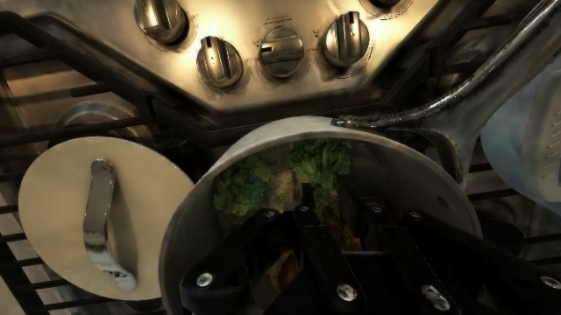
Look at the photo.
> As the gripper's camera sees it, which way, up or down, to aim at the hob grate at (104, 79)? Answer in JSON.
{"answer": "up"}
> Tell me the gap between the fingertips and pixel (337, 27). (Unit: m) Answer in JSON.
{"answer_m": 0.151}
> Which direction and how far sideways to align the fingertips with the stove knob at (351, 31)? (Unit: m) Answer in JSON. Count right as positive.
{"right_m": 0.026}
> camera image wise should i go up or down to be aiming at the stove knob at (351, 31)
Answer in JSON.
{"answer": "up"}
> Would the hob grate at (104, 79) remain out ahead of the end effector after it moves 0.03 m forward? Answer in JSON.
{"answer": true}
